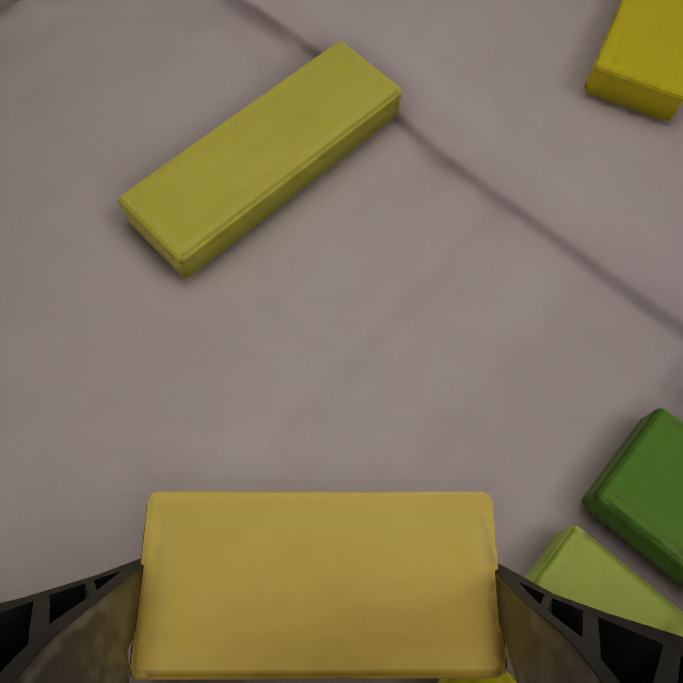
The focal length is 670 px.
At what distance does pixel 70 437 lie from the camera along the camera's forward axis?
0.585 ft

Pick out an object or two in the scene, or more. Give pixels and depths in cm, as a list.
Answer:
- long yellow-green block (260, 154): 20.0 cm
- pale yellow block (201, 618): 10.9 cm

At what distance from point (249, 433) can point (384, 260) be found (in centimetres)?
6.5

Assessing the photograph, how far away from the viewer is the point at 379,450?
17.9 centimetres

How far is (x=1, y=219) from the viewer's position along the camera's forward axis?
0.20 metres

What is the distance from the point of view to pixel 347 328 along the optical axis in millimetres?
192

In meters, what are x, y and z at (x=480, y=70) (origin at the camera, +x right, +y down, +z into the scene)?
(0.048, -0.093, 0.230)

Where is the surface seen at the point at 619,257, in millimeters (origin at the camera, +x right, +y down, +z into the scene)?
(83, -25, 202)

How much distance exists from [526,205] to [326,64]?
0.255 ft

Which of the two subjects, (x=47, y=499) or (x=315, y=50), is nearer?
(x=47, y=499)

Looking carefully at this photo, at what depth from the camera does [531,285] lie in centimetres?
19.9

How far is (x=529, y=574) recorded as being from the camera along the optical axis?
0.16 metres

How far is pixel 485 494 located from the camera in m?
0.12

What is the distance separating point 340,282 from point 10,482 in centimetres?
10.4

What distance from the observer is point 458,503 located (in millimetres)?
117

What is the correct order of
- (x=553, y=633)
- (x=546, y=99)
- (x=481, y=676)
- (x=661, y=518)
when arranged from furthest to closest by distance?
(x=546, y=99)
(x=661, y=518)
(x=481, y=676)
(x=553, y=633)

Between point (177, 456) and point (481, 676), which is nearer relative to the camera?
point (481, 676)

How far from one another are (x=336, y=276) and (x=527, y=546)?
91mm
